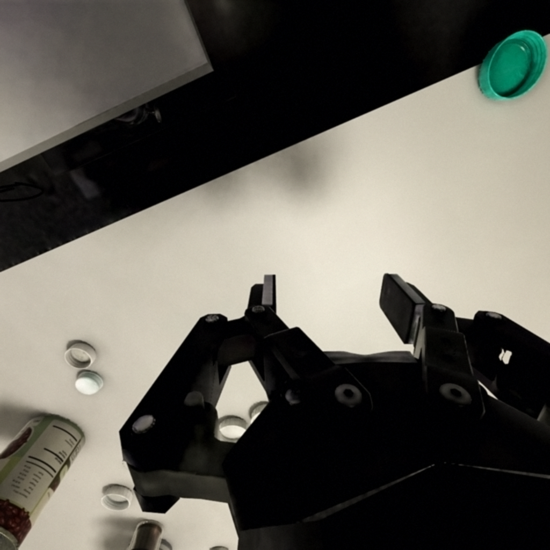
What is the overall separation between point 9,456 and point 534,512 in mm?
446

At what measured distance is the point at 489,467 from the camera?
6.0 centimetres

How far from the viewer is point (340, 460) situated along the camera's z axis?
62 millimetres

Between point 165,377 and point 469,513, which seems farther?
point 165,377

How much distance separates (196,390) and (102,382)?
313mm

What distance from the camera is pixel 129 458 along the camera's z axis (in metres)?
0.066

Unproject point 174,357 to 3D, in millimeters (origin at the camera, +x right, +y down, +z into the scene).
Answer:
(-33, 27, 92)

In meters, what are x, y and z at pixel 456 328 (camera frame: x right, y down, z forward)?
(0.067, 0.020, 0.104)

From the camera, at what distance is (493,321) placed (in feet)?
0.357

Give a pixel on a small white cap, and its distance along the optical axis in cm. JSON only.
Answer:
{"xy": [76, 356], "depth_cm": 31.3}

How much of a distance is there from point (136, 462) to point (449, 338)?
0.095 metres

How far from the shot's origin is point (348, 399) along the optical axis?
6.5 centimetres

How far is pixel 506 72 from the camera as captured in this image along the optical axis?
21.2 centimetres

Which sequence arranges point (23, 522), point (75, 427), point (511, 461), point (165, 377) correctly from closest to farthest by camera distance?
point (511, 461)
point (165, 377)
point (23, 522)
point (75, 427)

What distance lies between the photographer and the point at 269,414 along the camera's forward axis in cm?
7.5

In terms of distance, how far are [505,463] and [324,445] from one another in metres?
0.039

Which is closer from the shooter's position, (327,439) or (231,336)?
(327,439)

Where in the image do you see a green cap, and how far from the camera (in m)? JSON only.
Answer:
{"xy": [525, 58], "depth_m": 0.209}

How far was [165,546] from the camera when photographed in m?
0.460
